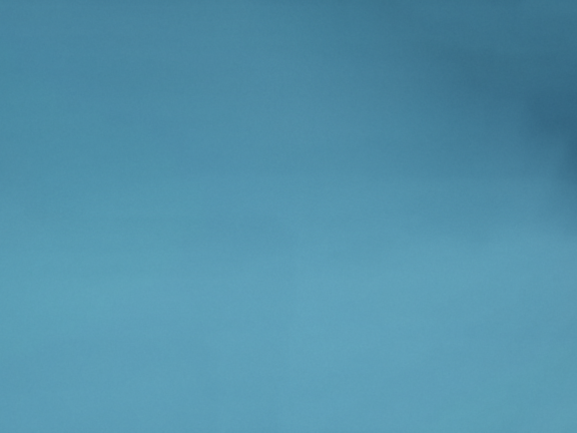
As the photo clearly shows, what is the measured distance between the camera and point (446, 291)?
6.8 centimetres

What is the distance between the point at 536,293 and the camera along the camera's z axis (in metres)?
0.068

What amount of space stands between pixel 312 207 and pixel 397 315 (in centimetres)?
1.3

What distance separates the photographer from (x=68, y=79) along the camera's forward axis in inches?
2.28

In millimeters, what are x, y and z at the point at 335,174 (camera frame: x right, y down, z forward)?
(3, -3, 62)

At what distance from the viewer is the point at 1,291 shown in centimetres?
6.8

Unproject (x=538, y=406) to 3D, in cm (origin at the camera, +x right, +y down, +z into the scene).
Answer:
(2.2, 1.7, 7.5)

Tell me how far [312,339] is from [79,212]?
2.2cm

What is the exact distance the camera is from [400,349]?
0.072 m

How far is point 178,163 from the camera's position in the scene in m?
0.062

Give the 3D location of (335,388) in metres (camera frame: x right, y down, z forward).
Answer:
(0.004, 0.015, 0.074)

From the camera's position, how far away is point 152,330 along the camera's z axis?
70 mm

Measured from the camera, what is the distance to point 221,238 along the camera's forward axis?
0.065 meters

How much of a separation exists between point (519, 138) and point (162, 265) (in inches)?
1.14

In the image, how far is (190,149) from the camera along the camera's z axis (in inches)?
2.40
